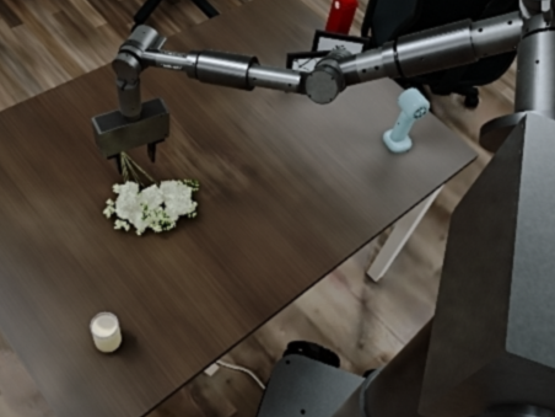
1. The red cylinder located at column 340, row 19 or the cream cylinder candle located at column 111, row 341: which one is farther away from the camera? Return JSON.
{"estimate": "red cylinder"}
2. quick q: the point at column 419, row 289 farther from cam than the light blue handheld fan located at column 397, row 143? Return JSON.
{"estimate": true}
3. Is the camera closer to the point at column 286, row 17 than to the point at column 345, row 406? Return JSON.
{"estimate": false}
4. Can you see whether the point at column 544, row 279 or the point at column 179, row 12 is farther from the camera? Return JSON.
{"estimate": "point at column 179, row 12"}
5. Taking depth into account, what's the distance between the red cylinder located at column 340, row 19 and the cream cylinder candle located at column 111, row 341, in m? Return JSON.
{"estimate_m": 1.1}
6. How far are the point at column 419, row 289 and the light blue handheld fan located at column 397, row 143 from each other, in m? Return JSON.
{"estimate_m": 0.8}
